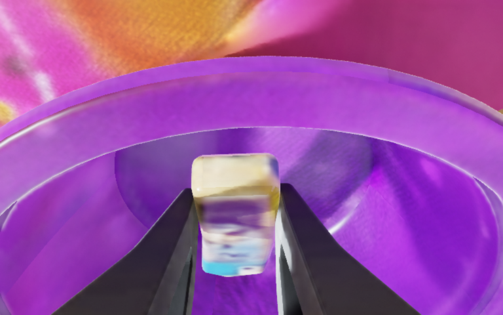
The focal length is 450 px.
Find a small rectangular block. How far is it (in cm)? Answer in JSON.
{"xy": [237, 232], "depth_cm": 12.3}
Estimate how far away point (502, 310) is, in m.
0.12
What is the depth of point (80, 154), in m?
0.07
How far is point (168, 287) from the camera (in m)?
0.08
